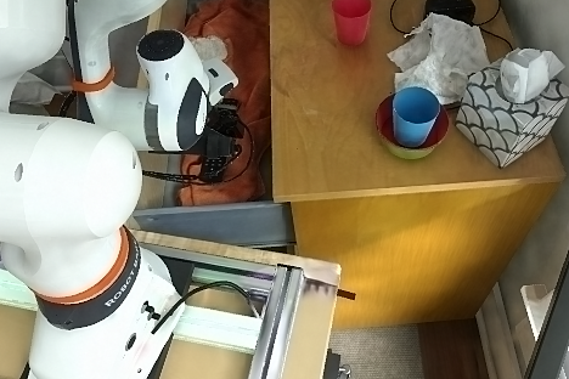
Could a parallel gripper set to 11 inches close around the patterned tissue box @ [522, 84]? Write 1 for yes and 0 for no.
1
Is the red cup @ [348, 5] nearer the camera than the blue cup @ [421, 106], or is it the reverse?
The blue cup
